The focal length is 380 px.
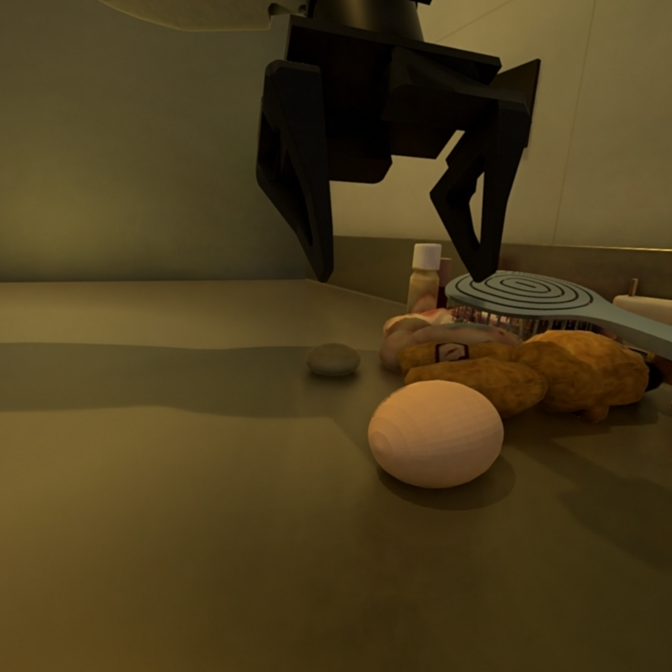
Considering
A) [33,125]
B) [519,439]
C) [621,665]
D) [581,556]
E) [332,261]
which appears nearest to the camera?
[621,665]

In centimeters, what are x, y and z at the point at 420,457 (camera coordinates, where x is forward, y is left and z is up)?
(13.3, -3.0, -4.2)

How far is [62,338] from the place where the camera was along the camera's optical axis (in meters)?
0.320

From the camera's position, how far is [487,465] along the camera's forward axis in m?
0.142

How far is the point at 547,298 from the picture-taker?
26.2 centimetres

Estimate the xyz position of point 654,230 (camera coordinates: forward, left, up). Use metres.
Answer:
(0.317, -0.275, 0.091)

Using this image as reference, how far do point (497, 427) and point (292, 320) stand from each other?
0.304m

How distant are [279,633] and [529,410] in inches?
7.08

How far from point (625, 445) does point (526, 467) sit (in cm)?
6.3

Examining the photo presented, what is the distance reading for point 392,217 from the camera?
62.0 centimetres

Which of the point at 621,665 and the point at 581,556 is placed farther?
the point at 581,556

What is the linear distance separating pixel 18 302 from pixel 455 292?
19.19 inches

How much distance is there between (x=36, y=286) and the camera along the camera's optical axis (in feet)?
1.887

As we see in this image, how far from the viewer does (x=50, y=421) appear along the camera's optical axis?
186 mm

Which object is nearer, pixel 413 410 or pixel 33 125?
pixel 413 410

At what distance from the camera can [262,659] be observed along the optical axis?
8.6cm

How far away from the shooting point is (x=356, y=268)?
66.6cm
